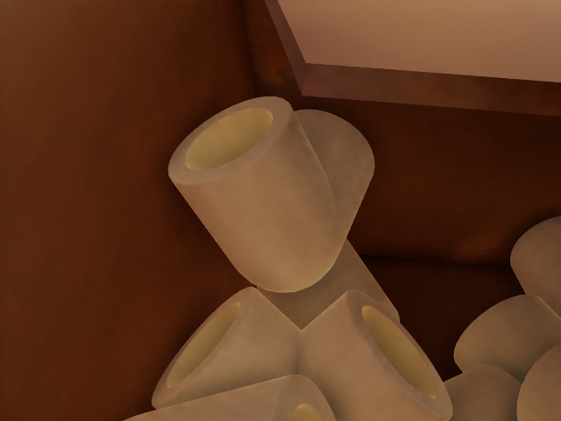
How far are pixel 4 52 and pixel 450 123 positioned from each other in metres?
0.125

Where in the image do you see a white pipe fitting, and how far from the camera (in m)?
[266, 195], 0.117 m

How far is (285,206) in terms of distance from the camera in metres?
0.120

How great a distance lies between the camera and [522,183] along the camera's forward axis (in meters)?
0.180

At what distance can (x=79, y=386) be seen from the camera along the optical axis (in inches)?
4.02

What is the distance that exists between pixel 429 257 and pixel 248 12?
0.116m

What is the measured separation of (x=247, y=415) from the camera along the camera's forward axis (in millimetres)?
78

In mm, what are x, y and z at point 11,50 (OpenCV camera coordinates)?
(-47, -28, 94)

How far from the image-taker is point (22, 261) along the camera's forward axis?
0.094 m

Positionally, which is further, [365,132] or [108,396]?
[365,132]

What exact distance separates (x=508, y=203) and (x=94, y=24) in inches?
5.75

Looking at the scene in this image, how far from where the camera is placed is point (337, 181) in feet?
0.447

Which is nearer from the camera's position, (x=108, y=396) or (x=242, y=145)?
(x=108, y=396)

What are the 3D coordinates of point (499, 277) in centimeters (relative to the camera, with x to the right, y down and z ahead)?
(8.4, 2.6, 20.4)

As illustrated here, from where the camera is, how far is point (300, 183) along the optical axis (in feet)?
0.397

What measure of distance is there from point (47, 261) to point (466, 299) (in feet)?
0.491

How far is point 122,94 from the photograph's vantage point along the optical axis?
117 millimetres

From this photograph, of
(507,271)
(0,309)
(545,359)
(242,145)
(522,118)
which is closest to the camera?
(0,309)
